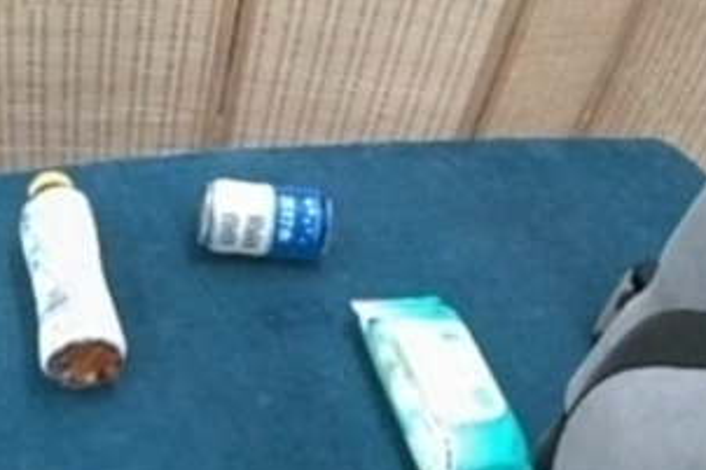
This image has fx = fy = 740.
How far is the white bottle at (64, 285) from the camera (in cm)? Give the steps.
Physical size: about 5.5 cm
Endpoints: (35, 290), (102, 279)
Size in the image = sqrt((102 - 35)^2 + (290 - 279)^2) = 68 px
Depth = focal length * physical size / size in the image = 740 * 5.5 / 68 = 59.9 cm
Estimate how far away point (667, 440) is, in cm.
15.3
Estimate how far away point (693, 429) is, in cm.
14.7
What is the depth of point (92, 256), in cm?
59.9
